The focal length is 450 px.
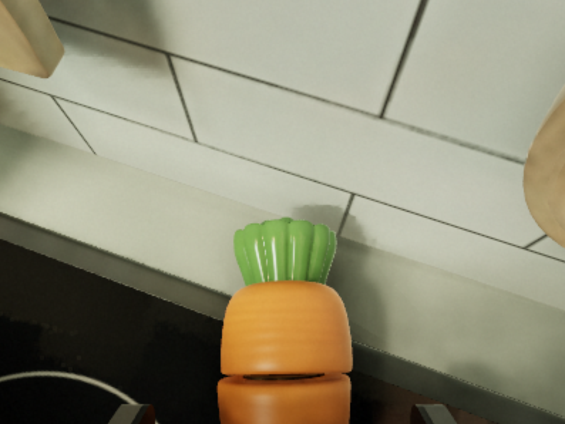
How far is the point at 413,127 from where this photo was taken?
3.71 inches

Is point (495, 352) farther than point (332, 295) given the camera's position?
Yes

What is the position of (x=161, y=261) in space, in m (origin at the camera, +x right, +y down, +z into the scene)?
(-0.043, 0.018, 0.160)

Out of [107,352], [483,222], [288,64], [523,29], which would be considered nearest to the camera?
[523,29]

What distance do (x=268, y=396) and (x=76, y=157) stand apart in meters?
0.123

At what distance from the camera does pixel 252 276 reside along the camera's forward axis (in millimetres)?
127

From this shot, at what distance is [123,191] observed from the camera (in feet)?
0.559

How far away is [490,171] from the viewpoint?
9.8 cm

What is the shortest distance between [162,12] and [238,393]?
87 mm

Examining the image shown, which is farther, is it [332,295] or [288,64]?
[332,295]

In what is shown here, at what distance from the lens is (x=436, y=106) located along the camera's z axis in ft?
0.283

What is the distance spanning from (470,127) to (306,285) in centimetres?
5.6

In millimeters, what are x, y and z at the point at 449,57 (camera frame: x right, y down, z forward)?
(27, -25, 75)

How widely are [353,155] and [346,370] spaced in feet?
0.182

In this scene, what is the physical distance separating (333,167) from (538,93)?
0.054 m

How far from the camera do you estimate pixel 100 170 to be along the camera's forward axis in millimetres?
174

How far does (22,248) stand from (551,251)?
0.549 feet

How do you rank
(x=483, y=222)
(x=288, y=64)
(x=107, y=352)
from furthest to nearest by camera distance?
1. (x=107, y=352)
2. (x=483, y=222)
3. (x=288, y=64)

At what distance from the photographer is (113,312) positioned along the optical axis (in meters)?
0.149

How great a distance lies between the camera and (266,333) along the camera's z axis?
0.363ft

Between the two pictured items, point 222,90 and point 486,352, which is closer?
point 222,90

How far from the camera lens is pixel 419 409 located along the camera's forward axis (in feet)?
0.329

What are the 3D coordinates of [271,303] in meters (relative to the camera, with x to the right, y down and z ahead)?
(-0.003, 0.024, 0.114)
